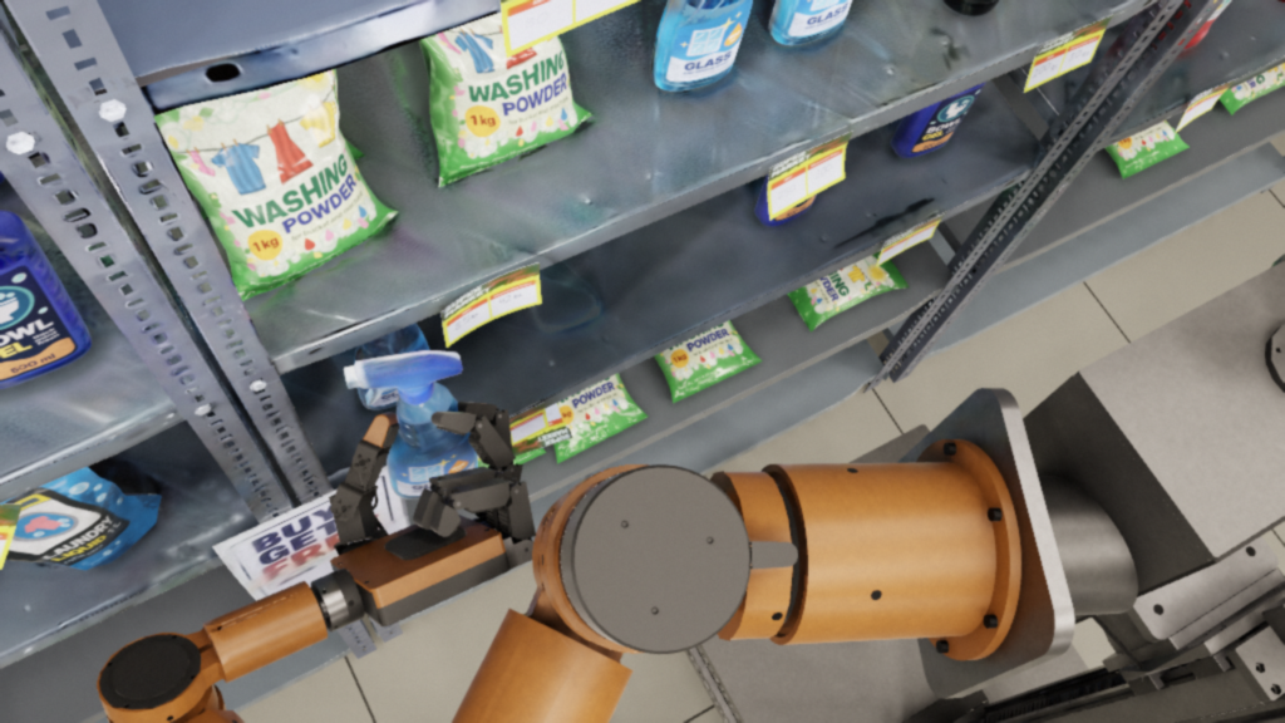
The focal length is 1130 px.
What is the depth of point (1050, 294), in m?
2.463
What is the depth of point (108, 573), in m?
1.257
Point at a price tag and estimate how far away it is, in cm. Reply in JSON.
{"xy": [513, 289], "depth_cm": 106.8}
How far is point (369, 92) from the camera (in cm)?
109.4
